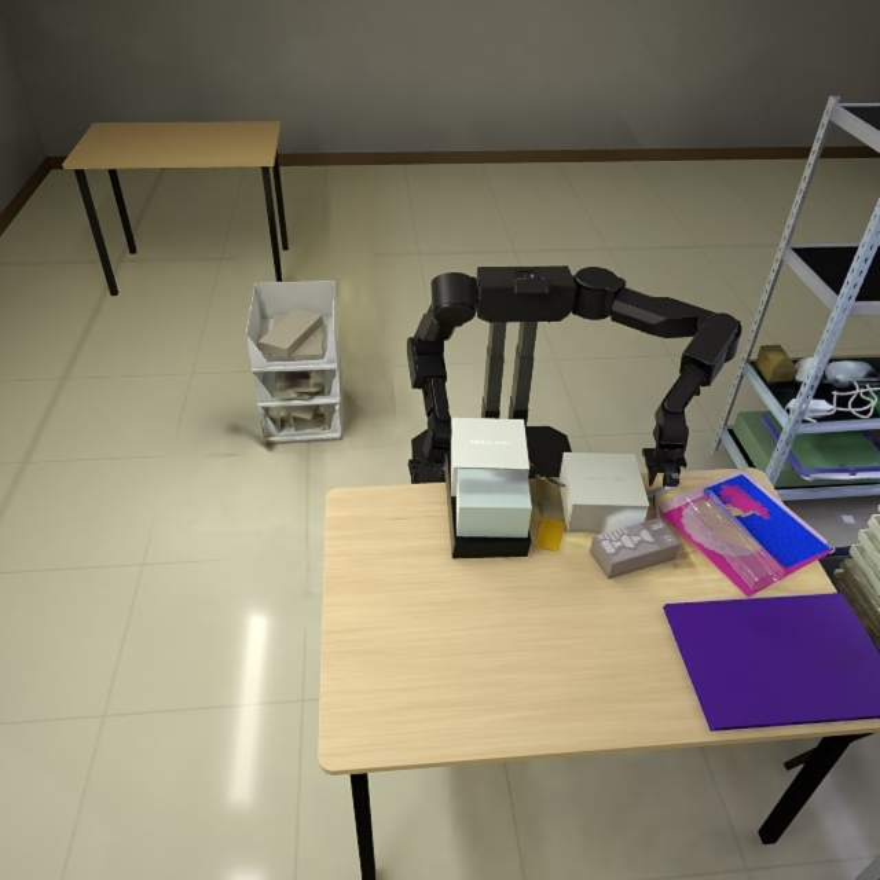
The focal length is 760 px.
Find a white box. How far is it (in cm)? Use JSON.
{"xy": [591, 505], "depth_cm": 185.6}
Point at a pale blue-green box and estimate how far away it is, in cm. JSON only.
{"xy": [476, 514], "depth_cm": 177.7}
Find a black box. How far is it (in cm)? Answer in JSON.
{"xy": [459, 542], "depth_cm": 181.1}
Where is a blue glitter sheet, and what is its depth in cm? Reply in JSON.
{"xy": [774, 530], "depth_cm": 193.7}
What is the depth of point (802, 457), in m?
2.861
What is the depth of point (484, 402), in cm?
249.8
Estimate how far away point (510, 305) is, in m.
2.079
